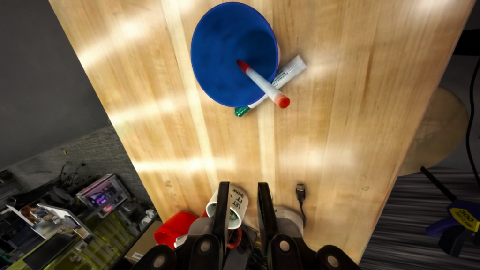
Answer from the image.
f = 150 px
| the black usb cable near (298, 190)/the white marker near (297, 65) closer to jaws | white marker |
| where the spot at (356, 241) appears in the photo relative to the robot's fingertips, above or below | below |
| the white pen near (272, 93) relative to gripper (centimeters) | 2.1 to the right, 6.6 up, 2.6 forward |
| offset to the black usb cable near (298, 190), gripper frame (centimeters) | 10.7 to the right, 12.8 down, 13.0 forward |
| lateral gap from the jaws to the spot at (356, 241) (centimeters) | 22.9 to the right |
